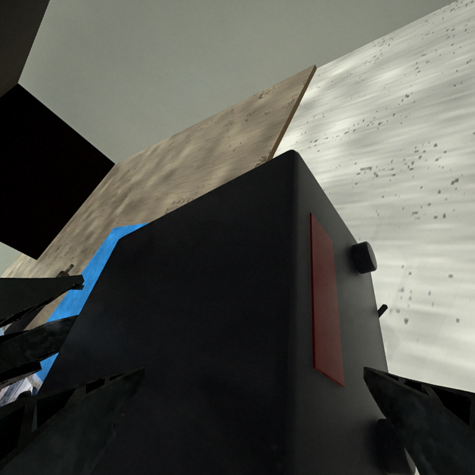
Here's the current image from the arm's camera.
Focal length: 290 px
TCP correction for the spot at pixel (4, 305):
13 cm left, then 1 cm up.
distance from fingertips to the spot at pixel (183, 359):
3 cm.
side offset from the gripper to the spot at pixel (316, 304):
3 cm right.
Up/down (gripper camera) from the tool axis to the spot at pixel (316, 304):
Up.
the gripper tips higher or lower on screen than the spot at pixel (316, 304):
Lower.
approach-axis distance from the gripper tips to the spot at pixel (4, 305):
5 cm.
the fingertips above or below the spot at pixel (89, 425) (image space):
Above.
